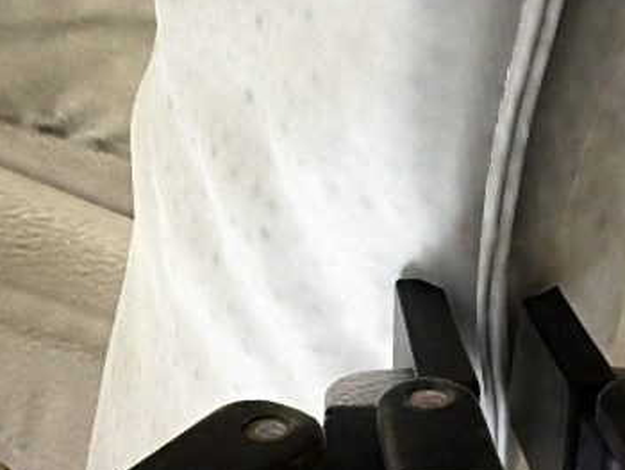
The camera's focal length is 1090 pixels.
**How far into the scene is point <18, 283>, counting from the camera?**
Point <18, 283> appears at a camera distance of 79.9 centimetres.

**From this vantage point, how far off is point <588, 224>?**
The depth of point <588, 224> is 16.7 centimetres.

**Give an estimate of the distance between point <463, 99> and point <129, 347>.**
Taking depth into account, point <463, 99> and point <129, 347> are 17.4 centimetres apart.

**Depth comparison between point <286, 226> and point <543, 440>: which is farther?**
Of point <286, 226> and point <543, 440>, the more distant from the viewpoint is point <286, 226>.

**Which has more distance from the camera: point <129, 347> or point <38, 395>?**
Of the pair point <38, 395> and point <129, 347>, the one farther out is point <38, 395>.

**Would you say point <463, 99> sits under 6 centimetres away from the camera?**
No.

